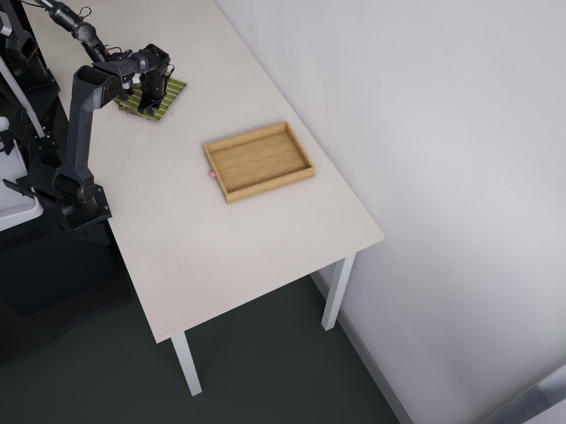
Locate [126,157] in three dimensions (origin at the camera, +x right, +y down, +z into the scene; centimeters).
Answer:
(-49.3, -17.1, 165.7)

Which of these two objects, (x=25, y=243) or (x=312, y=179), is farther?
(x=25, y=243)

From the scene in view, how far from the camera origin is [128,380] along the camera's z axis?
2000 millimetres

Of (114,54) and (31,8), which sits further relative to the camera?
(31,8)

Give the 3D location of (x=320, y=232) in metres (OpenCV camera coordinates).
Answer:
(0.110, 0.061, 1.524)

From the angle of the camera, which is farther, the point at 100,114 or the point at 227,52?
the point at 227,52

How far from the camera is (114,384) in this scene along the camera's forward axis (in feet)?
6.53

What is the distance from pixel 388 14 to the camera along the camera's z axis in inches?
44.57

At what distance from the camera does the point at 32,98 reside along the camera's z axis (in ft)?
5.77

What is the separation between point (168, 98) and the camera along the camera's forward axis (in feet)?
5.89

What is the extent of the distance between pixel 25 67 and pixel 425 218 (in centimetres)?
134.3

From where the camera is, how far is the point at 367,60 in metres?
1.28

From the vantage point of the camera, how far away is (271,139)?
5.642ft

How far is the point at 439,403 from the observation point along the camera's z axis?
1611 millimetres

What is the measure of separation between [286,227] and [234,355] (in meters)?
0.78

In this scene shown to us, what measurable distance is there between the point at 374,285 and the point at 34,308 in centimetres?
131.6

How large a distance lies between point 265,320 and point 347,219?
786 millimetres

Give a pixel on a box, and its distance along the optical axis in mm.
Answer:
[271,165], 1656 mm
